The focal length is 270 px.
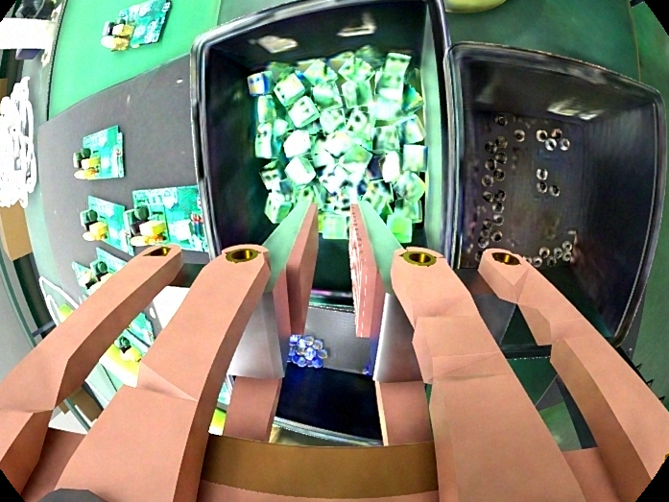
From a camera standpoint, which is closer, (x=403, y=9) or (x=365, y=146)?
(x=403, y=9)

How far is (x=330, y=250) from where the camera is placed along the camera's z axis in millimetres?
131

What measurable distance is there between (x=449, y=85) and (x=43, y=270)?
2.455 feet

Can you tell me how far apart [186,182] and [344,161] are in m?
0.116

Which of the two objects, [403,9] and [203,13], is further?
[203,13]

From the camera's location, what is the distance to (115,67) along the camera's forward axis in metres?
0.158

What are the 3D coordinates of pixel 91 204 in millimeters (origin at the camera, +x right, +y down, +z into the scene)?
(-256, -47, 207)

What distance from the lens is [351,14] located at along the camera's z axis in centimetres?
7.2

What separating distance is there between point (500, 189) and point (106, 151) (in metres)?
0.303

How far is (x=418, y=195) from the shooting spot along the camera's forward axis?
0.119 metres

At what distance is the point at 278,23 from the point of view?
0.076m

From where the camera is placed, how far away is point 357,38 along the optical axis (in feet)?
0.291

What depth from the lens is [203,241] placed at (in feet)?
0.572

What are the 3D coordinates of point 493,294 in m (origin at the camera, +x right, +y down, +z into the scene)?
(0.029, 0.008, 0.043)

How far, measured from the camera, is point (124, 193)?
0.189 metres

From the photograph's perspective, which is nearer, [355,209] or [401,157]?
[355,209]

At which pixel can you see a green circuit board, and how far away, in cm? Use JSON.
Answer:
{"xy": [148, 21], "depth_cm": 13.2}

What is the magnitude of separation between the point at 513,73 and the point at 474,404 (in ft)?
0.333
